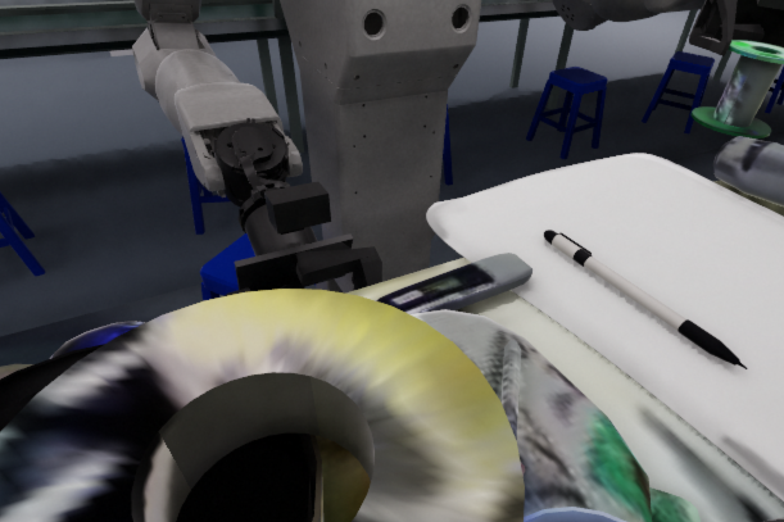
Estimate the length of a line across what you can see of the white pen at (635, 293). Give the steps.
Physical size: about 15.7 cm
Opposite edges: (545, 231), (747, 369)
Apparent size = sqrt((747 - 545)^2 + (369 - 231)^2) = 245 px
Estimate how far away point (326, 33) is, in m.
0.622
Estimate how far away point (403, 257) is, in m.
0.914
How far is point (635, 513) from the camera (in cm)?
19.8
